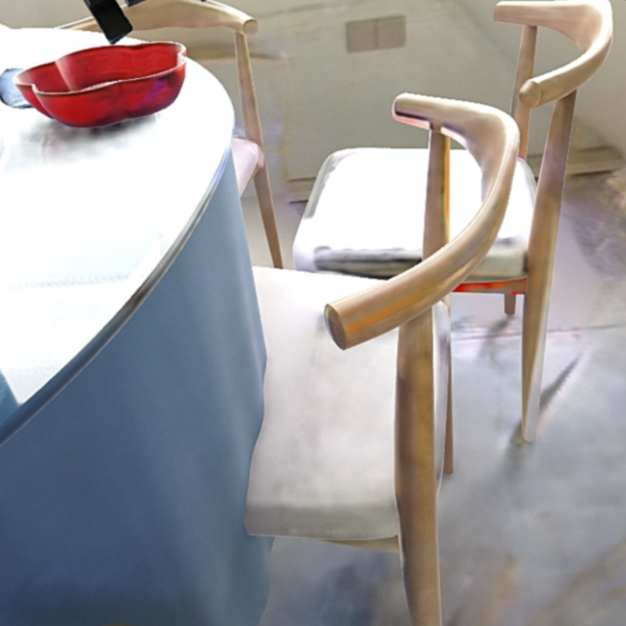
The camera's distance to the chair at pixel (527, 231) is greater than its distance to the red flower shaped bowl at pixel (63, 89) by 310 millimeters.
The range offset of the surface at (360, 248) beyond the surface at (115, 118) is 385 millimeters.
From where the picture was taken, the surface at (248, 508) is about 613 millimeters away.
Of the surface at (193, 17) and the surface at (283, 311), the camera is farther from the surface at (193, 17).
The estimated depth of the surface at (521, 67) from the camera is 1106 millimeters.
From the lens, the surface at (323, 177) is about 1197 millimeters away.
